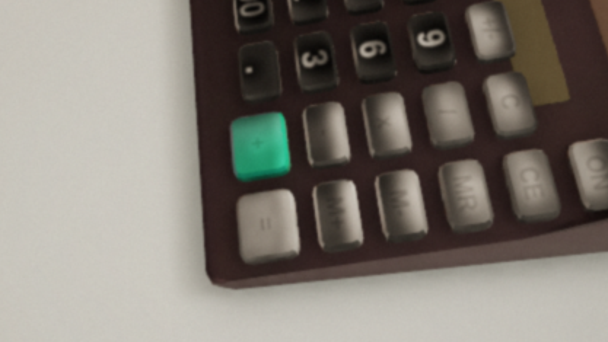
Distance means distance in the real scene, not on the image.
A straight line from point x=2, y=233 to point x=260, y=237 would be 7 centimetres long.
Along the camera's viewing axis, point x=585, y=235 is 18 centimetres out.
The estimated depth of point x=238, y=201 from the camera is 19 centimetres.
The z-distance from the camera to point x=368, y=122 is 19 centimetres.
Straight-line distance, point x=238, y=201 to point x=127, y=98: 5 centimetres.
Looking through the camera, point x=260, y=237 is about 18 centimetres away.
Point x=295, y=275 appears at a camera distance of 18 centimetres.
